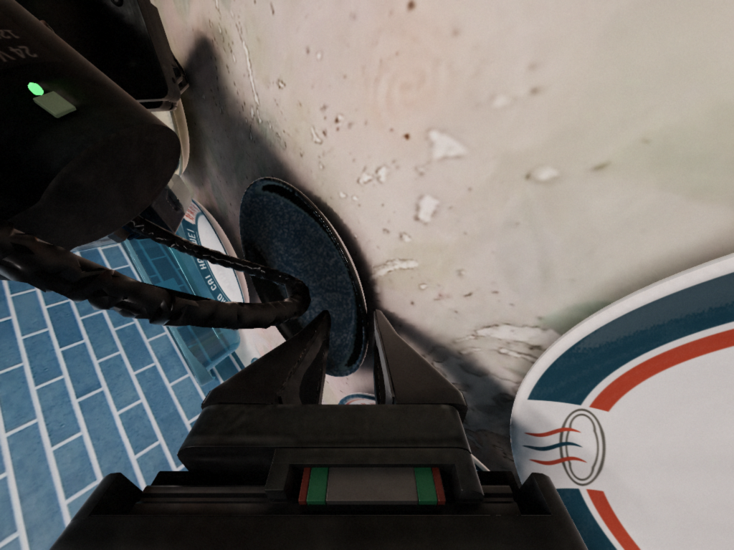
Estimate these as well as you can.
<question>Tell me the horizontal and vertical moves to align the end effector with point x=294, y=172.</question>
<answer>38 millimeters left, 74 millimeters up</answer>
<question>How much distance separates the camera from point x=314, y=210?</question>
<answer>about 127 millimeters</answer>
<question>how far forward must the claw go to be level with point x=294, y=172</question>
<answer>about 61 millimeters</answer>
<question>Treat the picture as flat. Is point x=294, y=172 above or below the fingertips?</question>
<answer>above</answer>
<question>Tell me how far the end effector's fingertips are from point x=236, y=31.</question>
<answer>about 189 millimeters</answer>
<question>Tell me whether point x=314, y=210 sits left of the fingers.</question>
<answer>yes</answer>
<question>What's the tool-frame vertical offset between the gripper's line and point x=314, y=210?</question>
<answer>61 millimeters up</answer>
